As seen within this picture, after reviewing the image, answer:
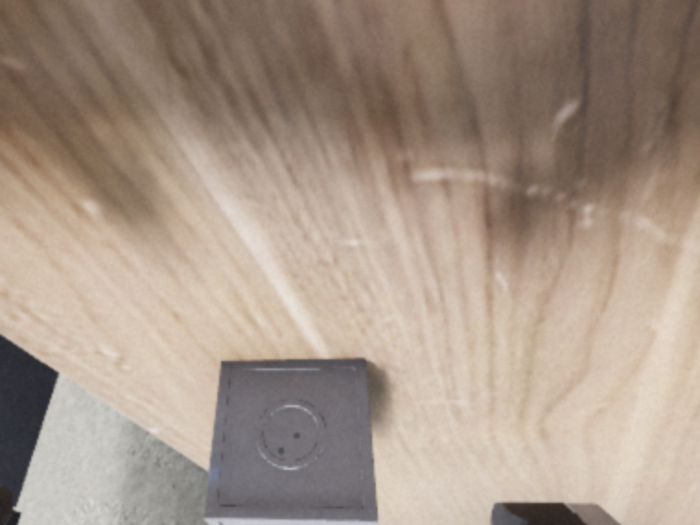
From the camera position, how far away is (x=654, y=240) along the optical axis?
0.147 m

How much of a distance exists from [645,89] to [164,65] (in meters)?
0.092

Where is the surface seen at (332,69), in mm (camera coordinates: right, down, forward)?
(-4, -37, 101)

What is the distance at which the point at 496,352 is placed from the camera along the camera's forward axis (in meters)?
0.190

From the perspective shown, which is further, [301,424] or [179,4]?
[301,424]

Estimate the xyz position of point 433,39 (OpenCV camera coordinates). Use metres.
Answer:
(0.014, -0.040, 0.098)

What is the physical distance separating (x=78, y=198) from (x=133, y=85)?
0.038 metres

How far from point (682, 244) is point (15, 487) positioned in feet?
1.442

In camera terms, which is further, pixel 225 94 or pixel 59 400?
pixel 59 400

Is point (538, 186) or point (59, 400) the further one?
point (59, 400)

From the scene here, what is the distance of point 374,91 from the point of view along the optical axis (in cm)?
10.5

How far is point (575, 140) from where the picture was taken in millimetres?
119

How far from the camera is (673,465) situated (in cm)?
28.5

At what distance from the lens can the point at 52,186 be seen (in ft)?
0.387

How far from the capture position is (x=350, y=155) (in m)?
0.118

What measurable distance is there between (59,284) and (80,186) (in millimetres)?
45

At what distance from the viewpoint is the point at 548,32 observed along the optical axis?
9.9cm
